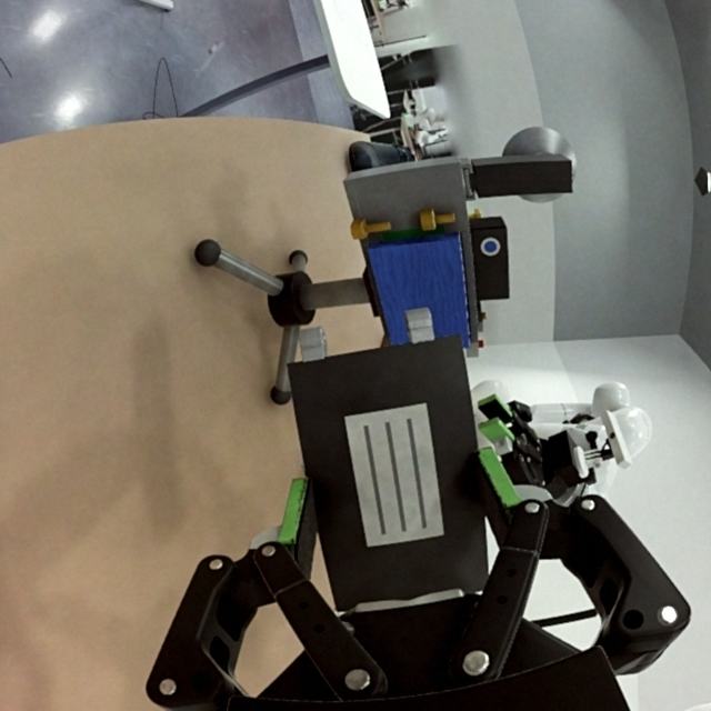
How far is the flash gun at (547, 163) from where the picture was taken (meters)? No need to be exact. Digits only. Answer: 0.17
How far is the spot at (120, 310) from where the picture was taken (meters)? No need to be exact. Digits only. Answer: 0.18
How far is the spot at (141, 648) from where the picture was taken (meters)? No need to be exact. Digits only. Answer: 0.14
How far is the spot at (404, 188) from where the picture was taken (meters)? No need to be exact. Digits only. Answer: 0.21
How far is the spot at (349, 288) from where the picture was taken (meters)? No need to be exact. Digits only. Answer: 0.28
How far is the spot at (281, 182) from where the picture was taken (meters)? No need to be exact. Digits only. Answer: 0.36
